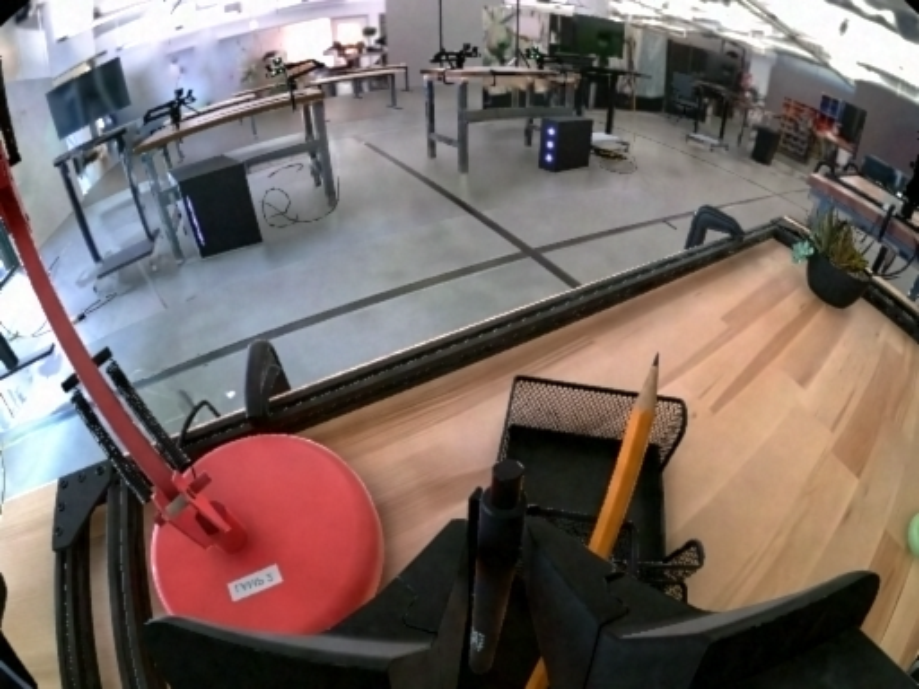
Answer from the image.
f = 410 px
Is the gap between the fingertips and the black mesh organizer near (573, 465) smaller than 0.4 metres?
yep
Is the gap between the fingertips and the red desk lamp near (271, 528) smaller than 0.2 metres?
yep
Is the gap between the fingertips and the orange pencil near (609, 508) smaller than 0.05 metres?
yep
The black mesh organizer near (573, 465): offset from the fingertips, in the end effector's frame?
right by 0.062 metres, down by 0.043 metres, forward by 0.136 metres
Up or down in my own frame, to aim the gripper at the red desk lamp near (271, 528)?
down
